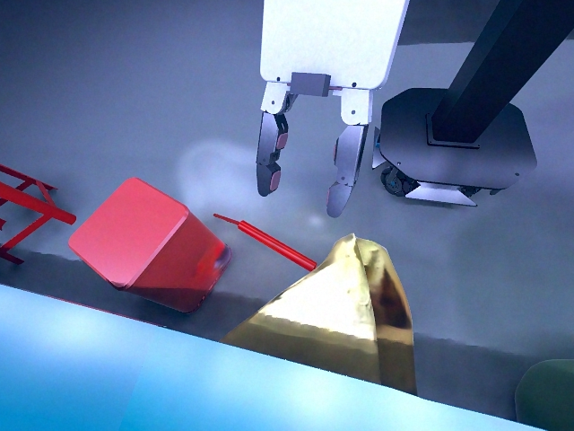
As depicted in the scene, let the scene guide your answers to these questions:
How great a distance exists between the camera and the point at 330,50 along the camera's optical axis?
0.892 ft

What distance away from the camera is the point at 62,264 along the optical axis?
1.122 meters

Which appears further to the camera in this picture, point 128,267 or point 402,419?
point 128,267

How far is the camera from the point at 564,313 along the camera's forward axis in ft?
3.113

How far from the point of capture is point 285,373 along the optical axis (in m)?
0.264

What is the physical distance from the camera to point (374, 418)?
9.65 inches

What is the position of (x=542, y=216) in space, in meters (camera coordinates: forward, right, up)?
(1.120, 1.073, -0.006)

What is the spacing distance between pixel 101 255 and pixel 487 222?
1.491 meters

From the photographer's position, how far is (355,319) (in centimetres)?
57.6

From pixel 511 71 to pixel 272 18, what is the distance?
0.805 meters

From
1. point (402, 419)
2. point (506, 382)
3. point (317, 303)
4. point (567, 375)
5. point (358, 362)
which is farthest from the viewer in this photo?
point (506, 382)

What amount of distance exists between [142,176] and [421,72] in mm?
1871

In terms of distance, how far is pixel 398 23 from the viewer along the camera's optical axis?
24.3cm

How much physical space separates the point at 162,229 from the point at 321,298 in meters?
0.495

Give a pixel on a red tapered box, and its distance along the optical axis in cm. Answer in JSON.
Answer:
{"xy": [175, 242], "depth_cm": 70.6}

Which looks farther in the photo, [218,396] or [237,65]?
[237,65]

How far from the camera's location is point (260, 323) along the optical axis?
59.5cm

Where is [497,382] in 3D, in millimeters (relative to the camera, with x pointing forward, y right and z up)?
(862, 691, -555)
